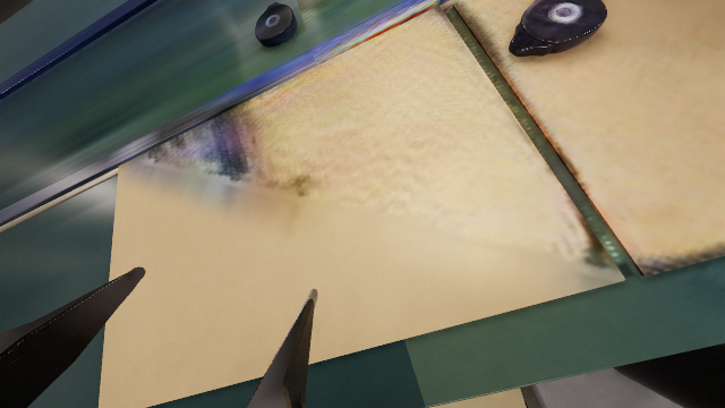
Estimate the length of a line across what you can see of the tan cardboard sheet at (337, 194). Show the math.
True size ≈ 56.1 cm
Opposite edges: (111, 254), (533, 143)
Apparent size = √((533 − 111)² + (254 − 143)²) = 436 px
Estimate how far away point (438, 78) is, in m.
0.272
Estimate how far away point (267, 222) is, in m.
0.282
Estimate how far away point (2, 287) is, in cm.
39.3
